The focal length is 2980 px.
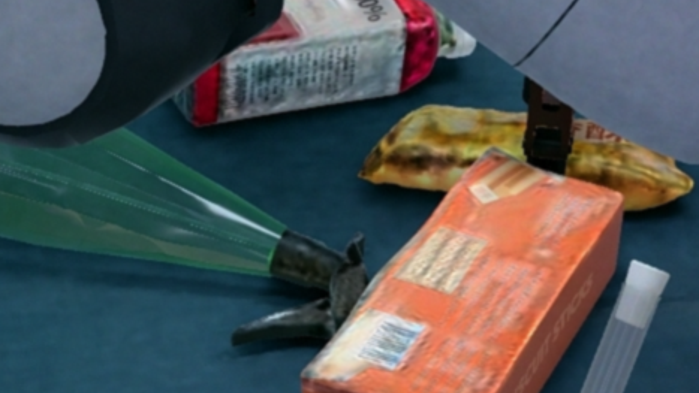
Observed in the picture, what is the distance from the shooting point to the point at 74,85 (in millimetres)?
793

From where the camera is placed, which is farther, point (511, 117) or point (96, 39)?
point (511, 117)

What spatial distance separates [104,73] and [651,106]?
0.483ft

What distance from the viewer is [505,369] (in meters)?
1.478

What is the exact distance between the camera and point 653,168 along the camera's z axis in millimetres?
1676

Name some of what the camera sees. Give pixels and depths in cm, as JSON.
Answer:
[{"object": "orange box", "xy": [455, 342], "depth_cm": 149.3}]

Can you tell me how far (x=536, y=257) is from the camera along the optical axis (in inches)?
61.23

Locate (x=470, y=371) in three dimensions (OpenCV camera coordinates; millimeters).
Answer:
(60, 87, 1475)

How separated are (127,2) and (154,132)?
94.5cm

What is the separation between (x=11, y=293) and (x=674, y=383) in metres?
0.355

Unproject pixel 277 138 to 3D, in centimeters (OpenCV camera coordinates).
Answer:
(-4.2, -3.4, 172.5)

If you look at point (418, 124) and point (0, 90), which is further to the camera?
point (418, 124)

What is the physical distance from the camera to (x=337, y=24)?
5.652ft

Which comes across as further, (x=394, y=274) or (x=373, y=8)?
(x=373, y=8)

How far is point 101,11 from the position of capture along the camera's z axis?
0.780 m

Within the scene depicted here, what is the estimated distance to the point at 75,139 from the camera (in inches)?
32.11

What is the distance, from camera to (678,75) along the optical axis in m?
0.792

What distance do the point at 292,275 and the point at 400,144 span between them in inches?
4.86
